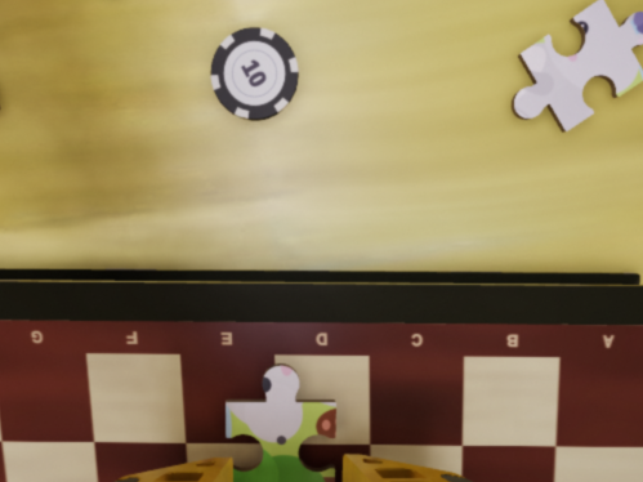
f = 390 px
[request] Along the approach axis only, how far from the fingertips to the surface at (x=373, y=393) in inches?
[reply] 1
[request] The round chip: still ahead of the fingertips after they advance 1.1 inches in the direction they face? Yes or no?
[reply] Yes
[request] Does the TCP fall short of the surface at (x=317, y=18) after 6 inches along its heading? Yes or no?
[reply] No
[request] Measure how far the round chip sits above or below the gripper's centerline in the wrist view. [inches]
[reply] up 6
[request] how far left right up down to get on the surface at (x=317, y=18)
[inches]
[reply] right 1; up 7
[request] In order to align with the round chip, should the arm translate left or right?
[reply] left
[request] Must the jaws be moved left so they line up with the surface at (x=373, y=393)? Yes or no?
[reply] No
